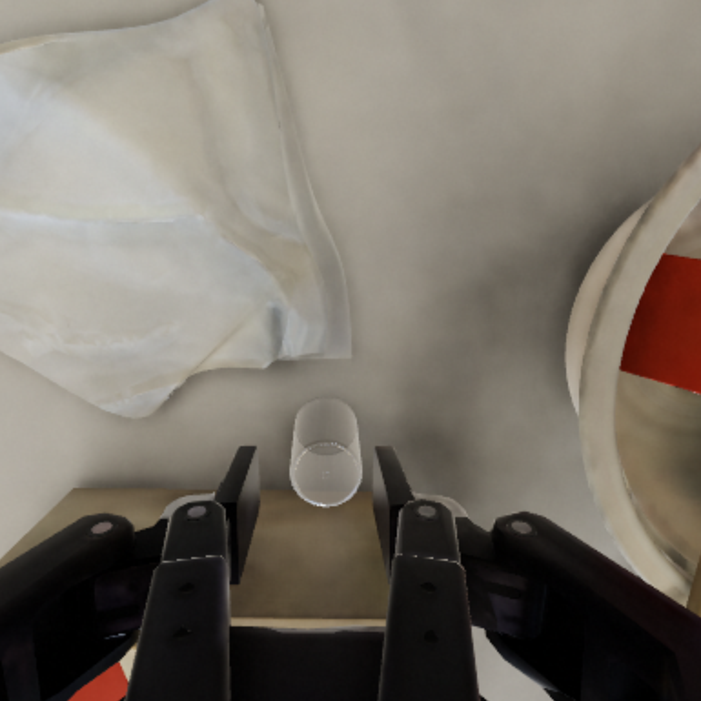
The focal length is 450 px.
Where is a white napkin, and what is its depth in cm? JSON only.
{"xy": [91, 232], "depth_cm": 14.8}
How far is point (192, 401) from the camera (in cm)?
16.7
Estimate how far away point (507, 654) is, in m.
0.091
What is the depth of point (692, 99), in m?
0.146
